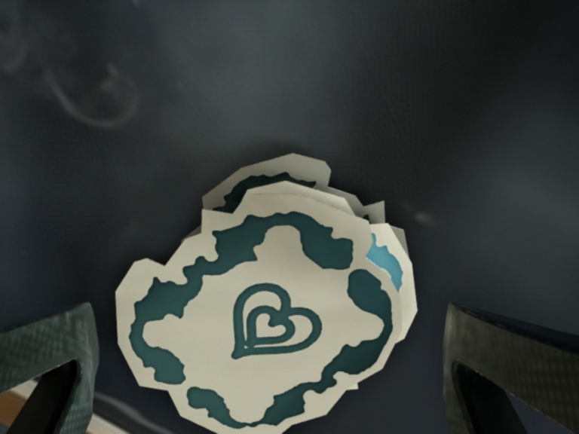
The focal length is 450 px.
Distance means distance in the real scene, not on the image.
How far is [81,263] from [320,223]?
58mm

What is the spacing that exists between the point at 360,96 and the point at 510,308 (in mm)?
65

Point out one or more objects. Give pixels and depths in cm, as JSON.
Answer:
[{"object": "emblem tag", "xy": [297, 326], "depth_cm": 10.4}]

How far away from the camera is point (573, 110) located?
0.317 ft

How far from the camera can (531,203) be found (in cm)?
10.3

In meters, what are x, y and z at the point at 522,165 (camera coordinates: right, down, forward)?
(0.052, -0.012, 0.100)

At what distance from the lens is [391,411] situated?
0.120 m

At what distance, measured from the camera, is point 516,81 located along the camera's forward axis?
0.310ft

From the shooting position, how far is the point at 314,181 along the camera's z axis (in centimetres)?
9.8

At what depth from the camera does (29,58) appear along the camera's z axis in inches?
3.63

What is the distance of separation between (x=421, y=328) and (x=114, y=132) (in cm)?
8.7

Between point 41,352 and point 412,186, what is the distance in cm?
7.9

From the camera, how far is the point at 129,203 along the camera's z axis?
10.2 centimetres

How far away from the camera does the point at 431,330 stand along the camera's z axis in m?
0.113

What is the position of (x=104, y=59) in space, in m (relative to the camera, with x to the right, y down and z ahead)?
(-0.038, -0.033, 0.092)
